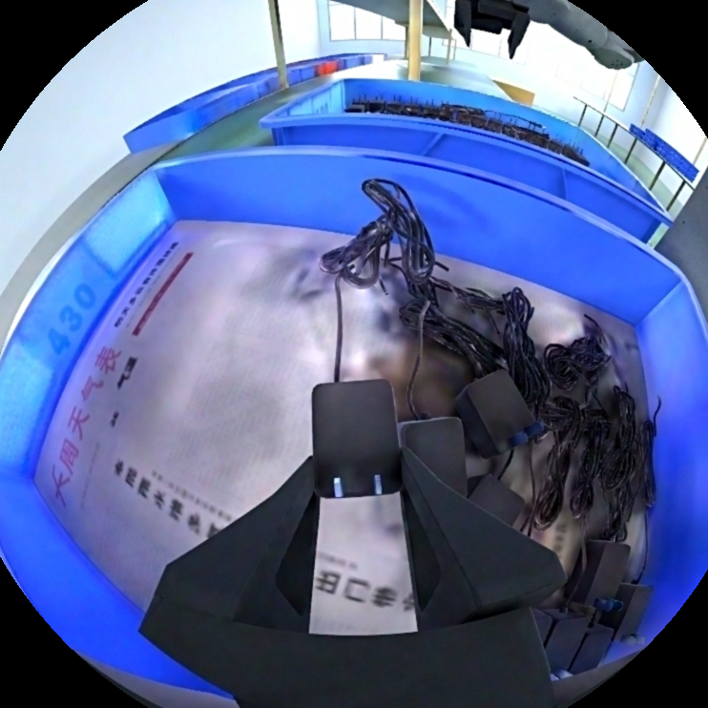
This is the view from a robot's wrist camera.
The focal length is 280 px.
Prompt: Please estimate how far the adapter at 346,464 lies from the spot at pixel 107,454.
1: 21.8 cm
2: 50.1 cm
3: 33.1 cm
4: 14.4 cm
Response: 1

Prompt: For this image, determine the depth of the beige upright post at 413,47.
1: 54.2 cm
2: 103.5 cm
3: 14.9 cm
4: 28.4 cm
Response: 1

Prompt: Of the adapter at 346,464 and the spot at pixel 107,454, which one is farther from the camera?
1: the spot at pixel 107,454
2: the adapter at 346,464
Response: 1

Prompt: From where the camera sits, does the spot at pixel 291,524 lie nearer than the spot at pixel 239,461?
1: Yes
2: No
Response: 1

